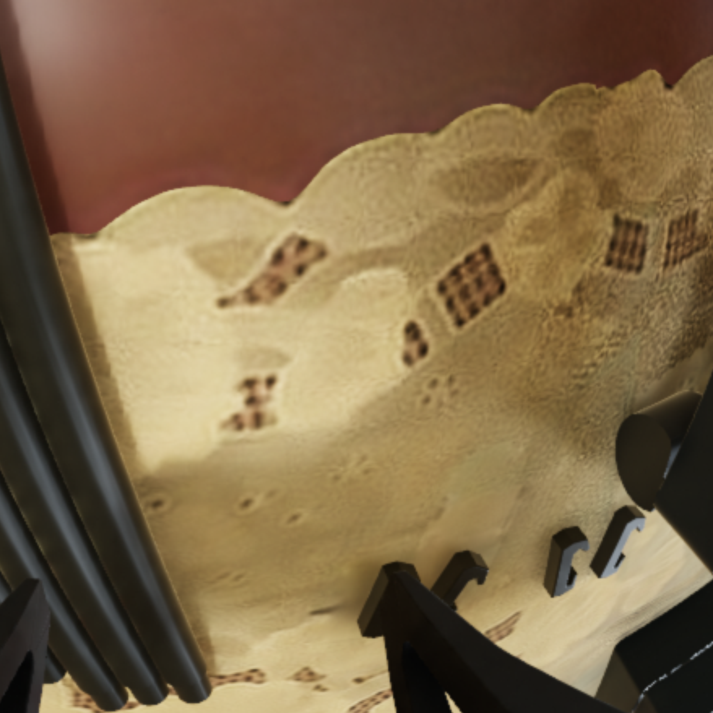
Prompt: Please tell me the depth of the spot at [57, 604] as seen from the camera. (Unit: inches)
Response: 6.1 inches

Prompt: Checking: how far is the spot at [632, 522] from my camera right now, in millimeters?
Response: 220 millimeters

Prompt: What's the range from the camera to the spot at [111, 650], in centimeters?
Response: 16.6 centimeters

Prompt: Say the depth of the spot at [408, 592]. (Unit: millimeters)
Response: 109 millimeters

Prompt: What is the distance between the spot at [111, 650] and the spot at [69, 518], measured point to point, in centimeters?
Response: 6.1 centimeters

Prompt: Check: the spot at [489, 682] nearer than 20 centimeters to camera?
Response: yep

